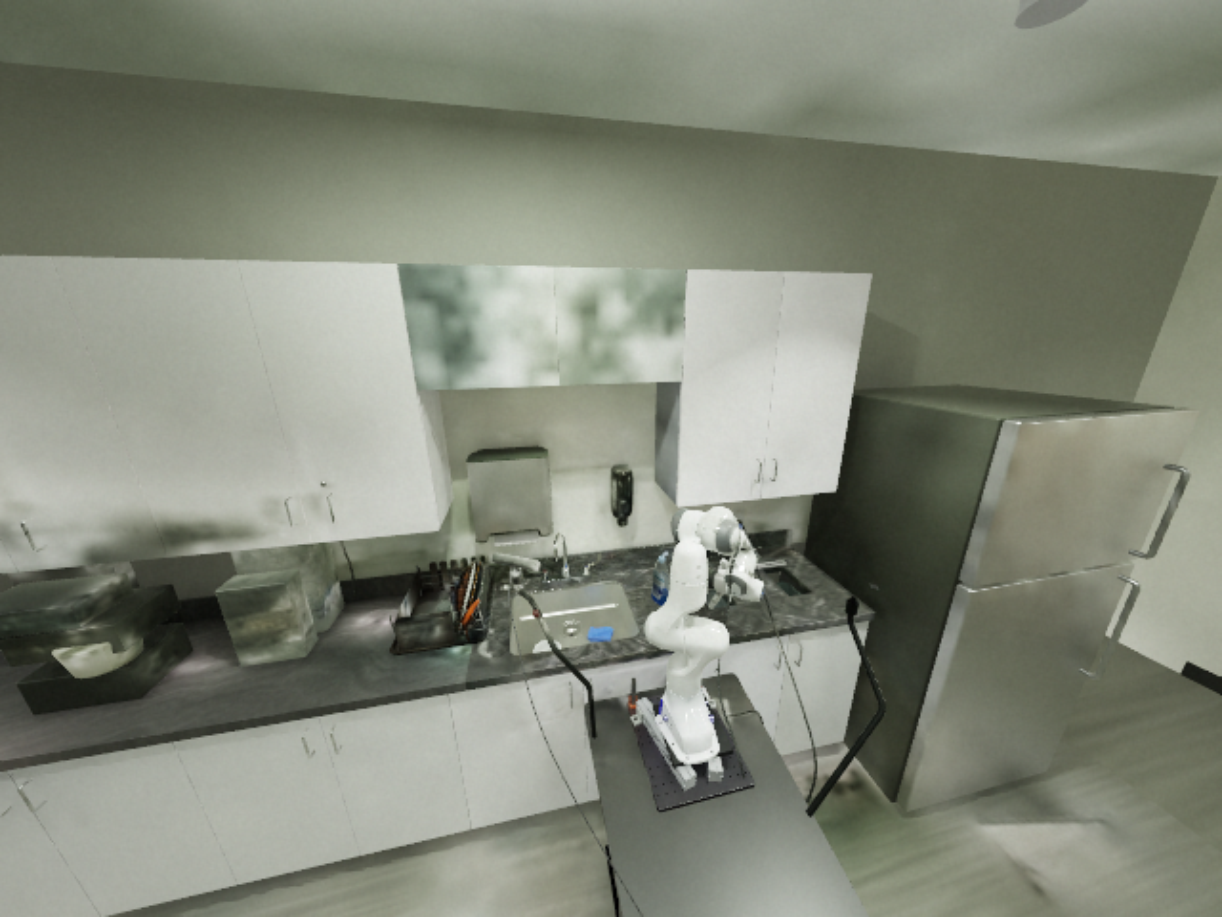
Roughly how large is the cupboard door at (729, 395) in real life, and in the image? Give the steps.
Real size ~ 93.1 cm
Endpoints: (724, 502), (735, 271)
Size in pixels = sqrt((735 - 724)**2 + (502 - 271)**2) = 231 px
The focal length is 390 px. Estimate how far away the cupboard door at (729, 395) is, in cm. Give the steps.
Distance from the camera = focal length * real size / size in pixels = 390 * 93.1 / 231 = 157.2 cm
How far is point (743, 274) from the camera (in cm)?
146.1
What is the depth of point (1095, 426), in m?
1.27
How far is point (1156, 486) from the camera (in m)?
1.41
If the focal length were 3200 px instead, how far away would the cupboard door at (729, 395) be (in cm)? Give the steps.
Distance from the camera = focal length * real size / size in pixels = 3200 * 93.1 / 231 = 1289.7 cm
